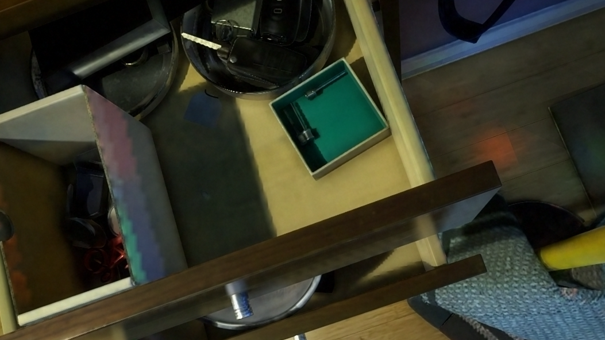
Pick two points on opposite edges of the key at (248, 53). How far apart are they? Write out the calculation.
Real span: about 3.1 cm
Edges: (245, 77), (250, 38)
Apparent span = sqrt((250 - 245)^2 + (77 - 38)^2) = 39 px
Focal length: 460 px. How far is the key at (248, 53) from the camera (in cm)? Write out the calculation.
Distance = focal length * real span / apparent span = 460 * 3.1 / 39 = 36.6 cm
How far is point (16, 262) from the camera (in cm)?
30.6
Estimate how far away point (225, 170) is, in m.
0.380
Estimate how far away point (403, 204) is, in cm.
24.8
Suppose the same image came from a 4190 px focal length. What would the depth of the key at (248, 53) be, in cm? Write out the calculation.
Distance = focal length * real span / apparent span = 4190 * 3.1 / 39 = 333.1 cm
